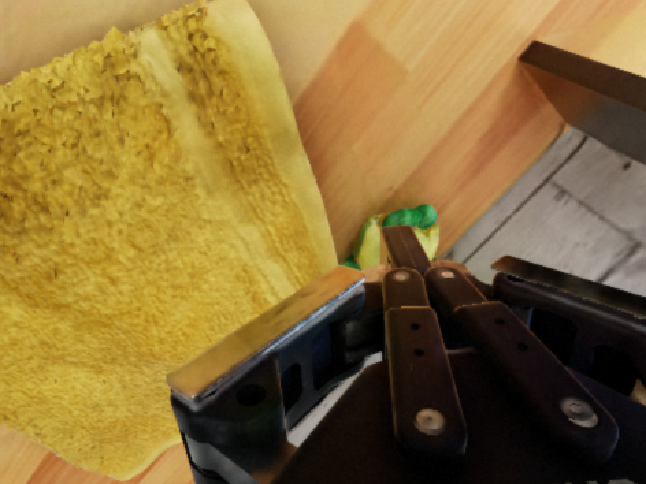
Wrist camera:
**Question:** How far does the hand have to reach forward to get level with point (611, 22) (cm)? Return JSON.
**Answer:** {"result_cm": 4.0}

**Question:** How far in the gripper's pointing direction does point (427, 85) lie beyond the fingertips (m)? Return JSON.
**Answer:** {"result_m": 0.026}

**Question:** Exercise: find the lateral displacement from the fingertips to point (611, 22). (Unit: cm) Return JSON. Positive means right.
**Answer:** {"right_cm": 8.9}

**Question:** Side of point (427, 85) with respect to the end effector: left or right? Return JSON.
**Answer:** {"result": "right"}

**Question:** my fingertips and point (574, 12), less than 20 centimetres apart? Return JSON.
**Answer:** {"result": true}

